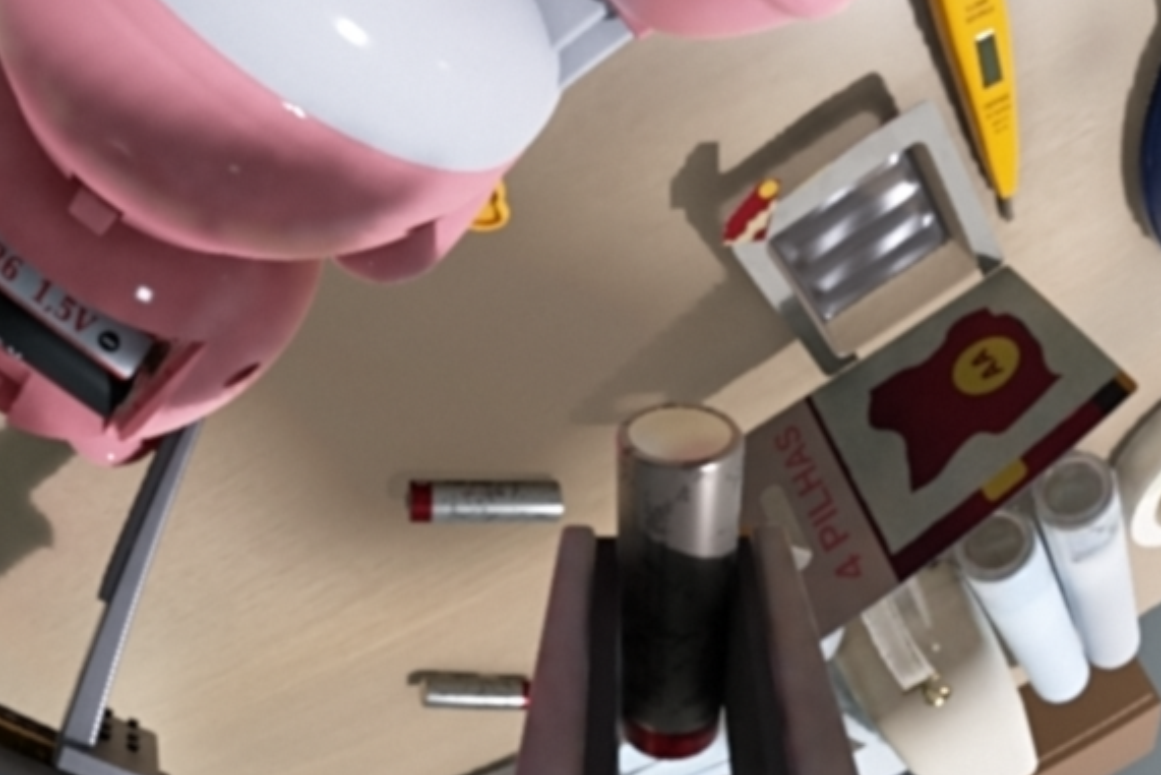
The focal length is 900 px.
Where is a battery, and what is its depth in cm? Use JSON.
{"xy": [659, 509], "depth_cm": 9.4}
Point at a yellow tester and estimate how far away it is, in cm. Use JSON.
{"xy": [972, 45], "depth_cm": 21.4}
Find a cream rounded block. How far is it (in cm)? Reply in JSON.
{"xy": [928, 639], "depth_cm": 37.9}
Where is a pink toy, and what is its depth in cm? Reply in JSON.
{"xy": [202, 55], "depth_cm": 7.9}
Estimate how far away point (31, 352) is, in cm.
14.4
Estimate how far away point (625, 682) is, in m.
0.11
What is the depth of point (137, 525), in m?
0.19
